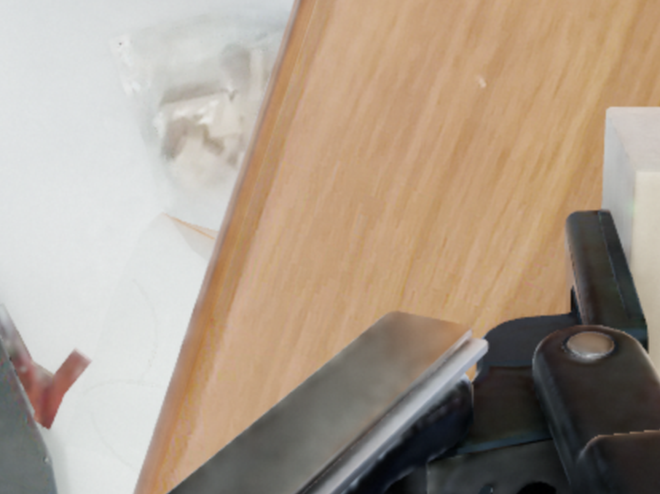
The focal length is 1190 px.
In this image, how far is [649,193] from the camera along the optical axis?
0.137m

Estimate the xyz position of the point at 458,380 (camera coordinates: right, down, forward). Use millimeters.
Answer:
(13, 13, 117)

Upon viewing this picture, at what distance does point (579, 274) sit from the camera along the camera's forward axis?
0.144 metres

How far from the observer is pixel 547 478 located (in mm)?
119

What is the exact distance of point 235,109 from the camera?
101.7 centimetres

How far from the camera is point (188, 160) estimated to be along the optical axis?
1.050 m

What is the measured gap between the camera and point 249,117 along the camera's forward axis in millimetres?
1020

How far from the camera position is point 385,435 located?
10.6 centimetres

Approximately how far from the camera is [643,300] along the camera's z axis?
0.466ft

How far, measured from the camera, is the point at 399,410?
11.0 centimetres

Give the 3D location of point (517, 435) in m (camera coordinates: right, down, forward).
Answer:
(0.019, 0.019, 0.118)
